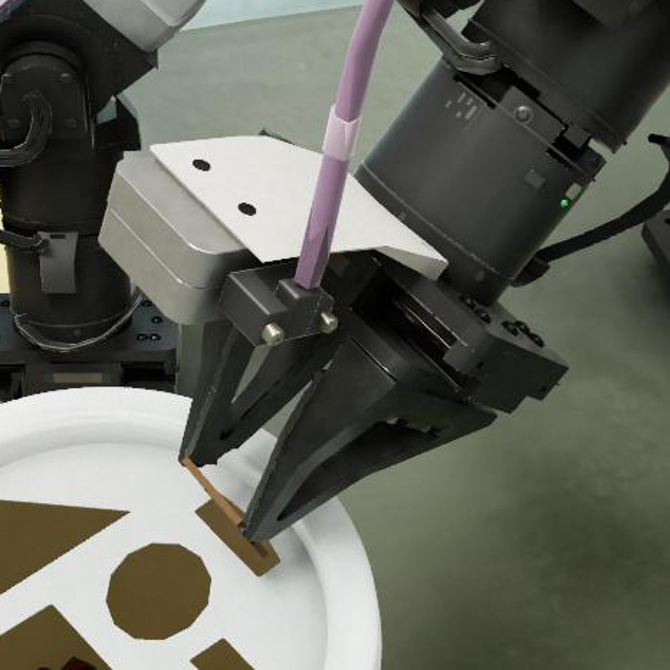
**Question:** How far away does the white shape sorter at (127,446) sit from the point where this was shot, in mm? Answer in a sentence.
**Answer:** Relative to the camera, the white shape sorter at (127,446) sits at a depth of 463 mm.

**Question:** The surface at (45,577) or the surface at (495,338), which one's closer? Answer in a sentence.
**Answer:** Of the surface at (495,338) and the surface at (45,577), the one in front from the camera's view is the surface at (495,338).

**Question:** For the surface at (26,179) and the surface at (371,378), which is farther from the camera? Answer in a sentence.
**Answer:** For the surface at (26,179) versus the surface at (371,378), the deeper object is the surface at (26,179).

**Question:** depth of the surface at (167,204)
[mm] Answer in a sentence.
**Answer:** The surface at (167,204) sits 327 mm from the camera.

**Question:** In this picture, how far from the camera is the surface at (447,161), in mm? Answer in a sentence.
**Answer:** The image puts the surface at (447,161) at a depth of 365 mm.

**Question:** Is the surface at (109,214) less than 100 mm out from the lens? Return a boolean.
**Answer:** False

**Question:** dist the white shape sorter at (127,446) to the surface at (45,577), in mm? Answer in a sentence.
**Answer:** Between the white shape sorter at (127,446) and the surface at (45,577), the distance is 57 mm.

